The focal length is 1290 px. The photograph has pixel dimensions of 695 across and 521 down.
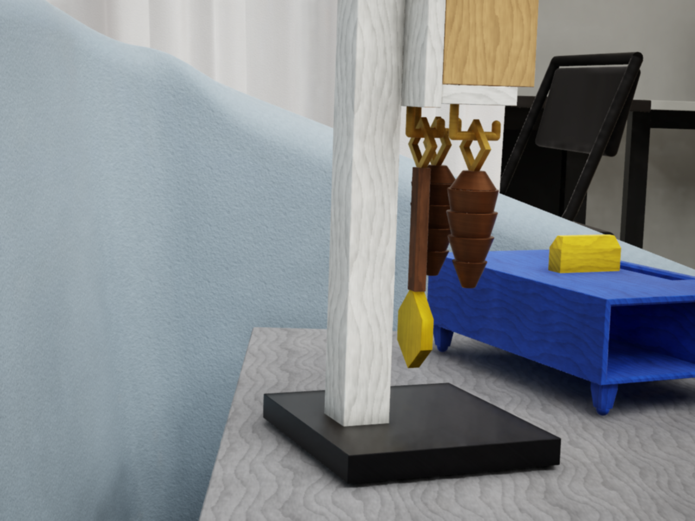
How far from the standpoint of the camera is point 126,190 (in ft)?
2.937

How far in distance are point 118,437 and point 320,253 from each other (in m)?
0.189

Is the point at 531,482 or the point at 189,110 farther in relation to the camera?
the point at 189,110

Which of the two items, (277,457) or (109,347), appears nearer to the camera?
(277,457)

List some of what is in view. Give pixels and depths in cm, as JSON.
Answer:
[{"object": "pendulum", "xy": [411, 309], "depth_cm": 58.6}, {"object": "clock stand", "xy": [454, 428], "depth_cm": 57.3}, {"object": "weight", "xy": [478, 226], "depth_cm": 56.3}]

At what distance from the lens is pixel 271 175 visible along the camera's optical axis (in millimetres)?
911

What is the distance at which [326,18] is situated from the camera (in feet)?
4.822

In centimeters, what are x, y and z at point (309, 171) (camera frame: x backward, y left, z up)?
(-91.1, 2.7, 6.3)

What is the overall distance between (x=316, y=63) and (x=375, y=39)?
3.076ft

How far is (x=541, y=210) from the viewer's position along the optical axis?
37.61 inches

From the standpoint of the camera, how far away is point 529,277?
71.4 centimetres

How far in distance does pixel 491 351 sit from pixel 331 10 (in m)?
0.736

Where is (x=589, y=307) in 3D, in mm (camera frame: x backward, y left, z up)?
(-657, -123, -24)

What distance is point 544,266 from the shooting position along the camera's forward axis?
29.88 inches

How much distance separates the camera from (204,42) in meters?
1.425

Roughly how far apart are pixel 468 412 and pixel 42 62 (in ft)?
1.065

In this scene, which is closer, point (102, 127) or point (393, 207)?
point (393, 207)

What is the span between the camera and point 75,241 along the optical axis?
789 millimetres
